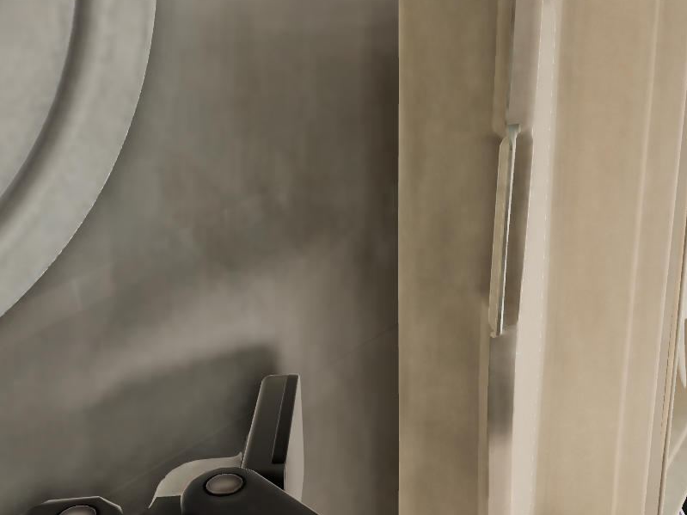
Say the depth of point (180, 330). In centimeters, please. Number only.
13.5

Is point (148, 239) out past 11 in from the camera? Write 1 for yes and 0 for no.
0

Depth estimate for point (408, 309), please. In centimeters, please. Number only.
15.3

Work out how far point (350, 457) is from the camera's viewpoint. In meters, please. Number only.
0.187

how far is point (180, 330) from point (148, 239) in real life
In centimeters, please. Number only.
1.8

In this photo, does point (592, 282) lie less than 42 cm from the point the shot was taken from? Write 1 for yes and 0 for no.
1

